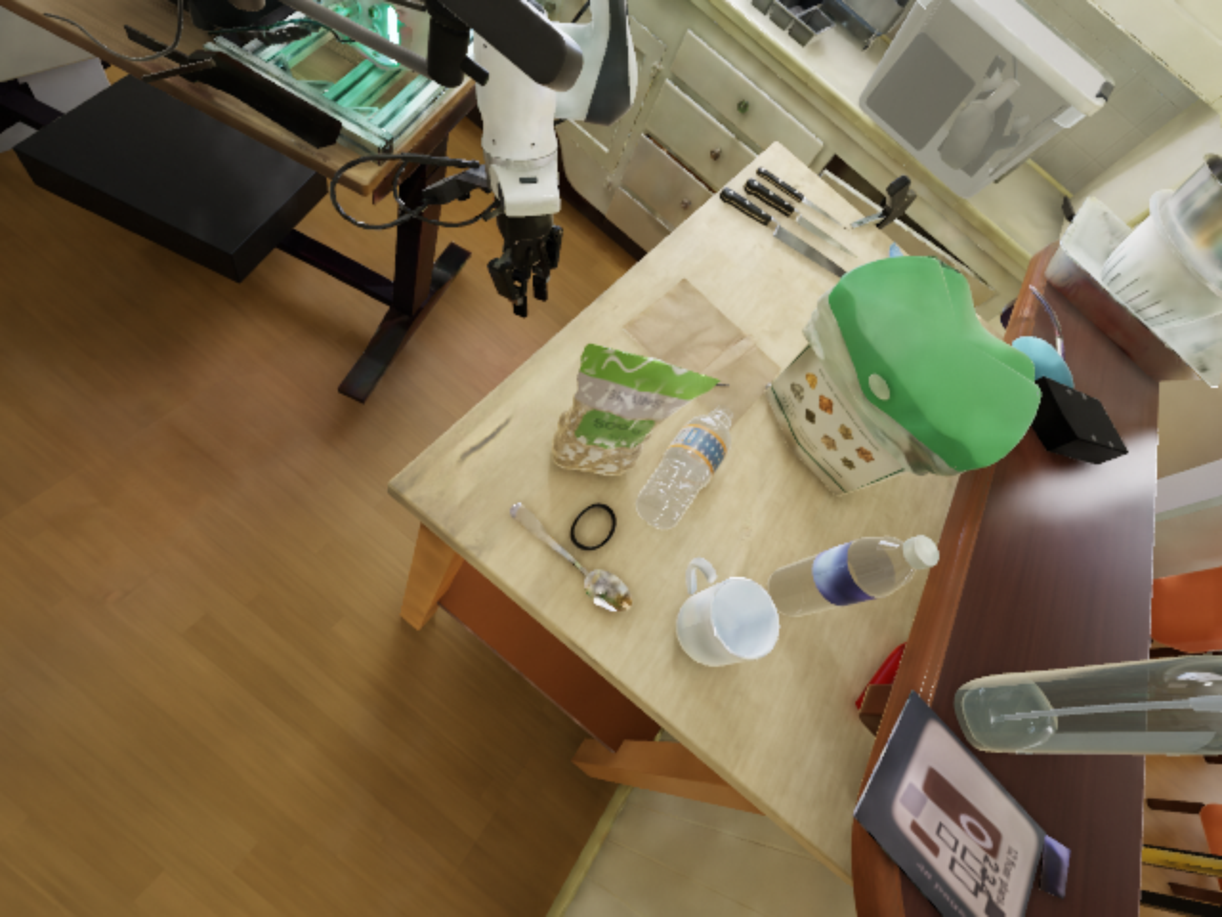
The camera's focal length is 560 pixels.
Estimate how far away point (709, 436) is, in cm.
68.3
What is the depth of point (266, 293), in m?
1.58
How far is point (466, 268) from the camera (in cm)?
185.9
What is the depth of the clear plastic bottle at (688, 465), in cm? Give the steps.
Physical span ≈ 6.3 cm
Edges: (666, 450), (710, 480)
Span in pixels = √((710 − 666)² + (480 − 450)²) = 53 px
Depth = focal length × physical span / span in pixels = 560 × 6.3 / 53 = 66.6 cm
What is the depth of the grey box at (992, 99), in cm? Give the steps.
Physical span ≈ 39.3 cm
Edges: (903, 21), (1042, 143)
Span in pixels = √((1042 − 903)² + (143 − 21)²) = 185 px
Depth = focal length × physical span / span in pixels = 560 × 39.3 / 185 = 119.0 cm
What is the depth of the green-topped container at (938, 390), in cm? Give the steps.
Physical span ≈ 25.9 cm
Edges: (822, 294), (964, 471)
Span in pixels = √((964 − 822)² + (471 − 294)²) = 227 px
Depth = focal length × physical span / span in pixels = 560 × 25.9 / 227 = 63.9 cm
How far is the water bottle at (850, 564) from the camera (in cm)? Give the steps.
Physical span ≈ 6.1 cm
Edges: (845, 542), (860, 601)
Span in pixels = √((860 − 845)² + (601 − 542)²) = 61 px
Depth = focal length × physical span / span in pixels = 560 × 6.1 / 61 = 56.0 cm
